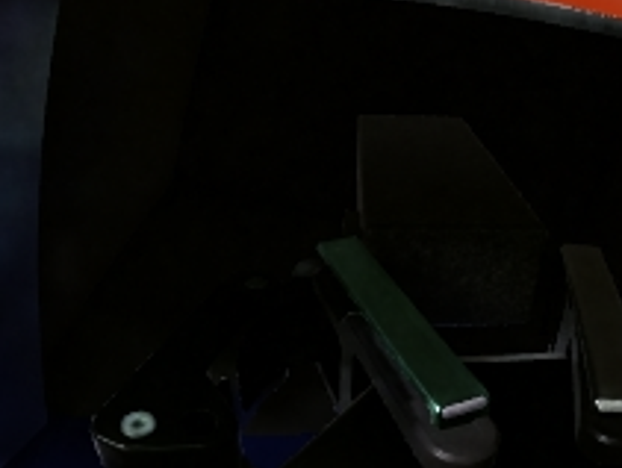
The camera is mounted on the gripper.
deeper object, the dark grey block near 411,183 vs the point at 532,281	the dark grey block near 411,183
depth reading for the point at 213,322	11 cm
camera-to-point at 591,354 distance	8 cm
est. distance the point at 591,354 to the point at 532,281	6 cm
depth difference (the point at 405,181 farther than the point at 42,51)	7 cm
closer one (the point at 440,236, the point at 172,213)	the point at 440,236
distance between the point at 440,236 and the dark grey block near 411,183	3 cm
